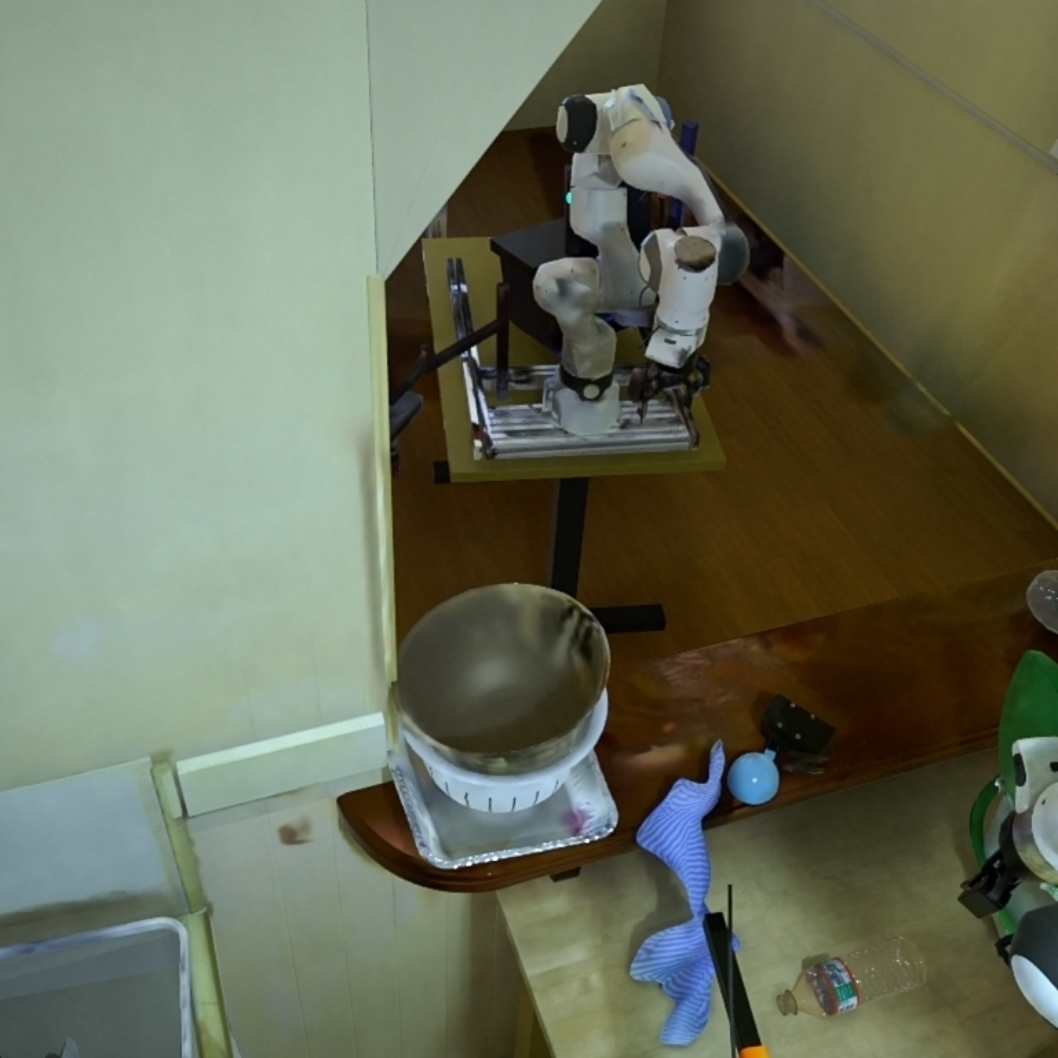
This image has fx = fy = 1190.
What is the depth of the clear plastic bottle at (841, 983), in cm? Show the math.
Actual size ≈ 19.5 cm
Edge pixels: (778, 1007), (921, 955)
Apparent size = sqrt((921 - 778)^2 + (1007 - 955)^2) = 152 px
Distance from the camera = focal length * actual size / apparent size = 1190 * 19.5 / 152 = 152.7 cm
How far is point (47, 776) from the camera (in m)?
1.335
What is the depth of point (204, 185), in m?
0.946
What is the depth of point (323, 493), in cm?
120.0
